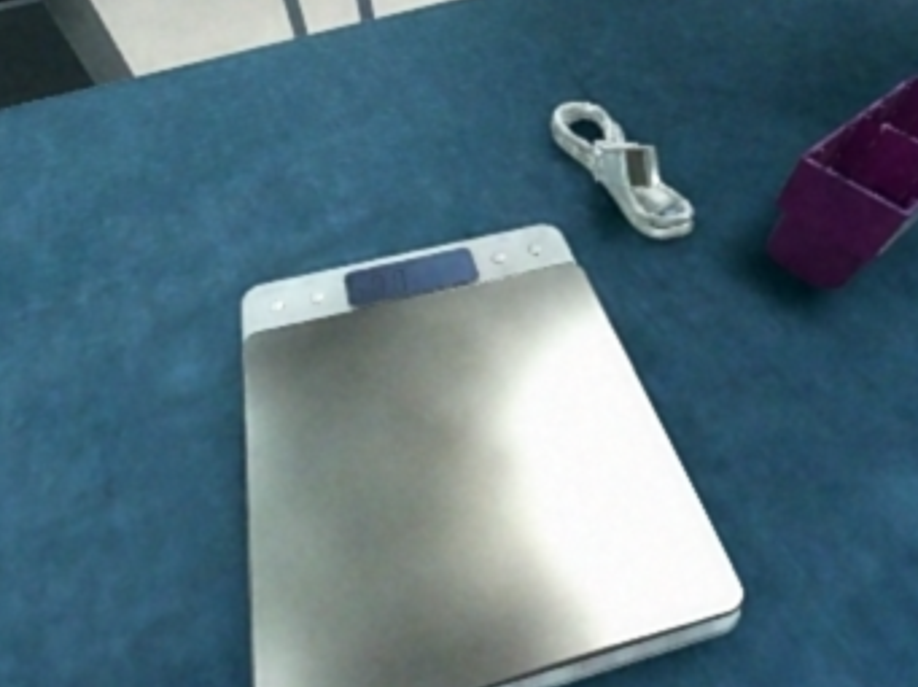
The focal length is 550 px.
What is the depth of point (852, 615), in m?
0.12
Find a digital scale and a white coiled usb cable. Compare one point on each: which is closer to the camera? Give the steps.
Digital scale: at (493, 472), depth ≈ 12.7 cm
White coiled usb cable: at (636, 176), depth ≈ 17.5 cm
Compare the depths: 12.7 < 17.5
Closer: digital scale
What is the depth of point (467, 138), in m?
0.22
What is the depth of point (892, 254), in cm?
18.1
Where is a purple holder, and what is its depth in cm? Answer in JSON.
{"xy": [860, 165], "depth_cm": 17.1}
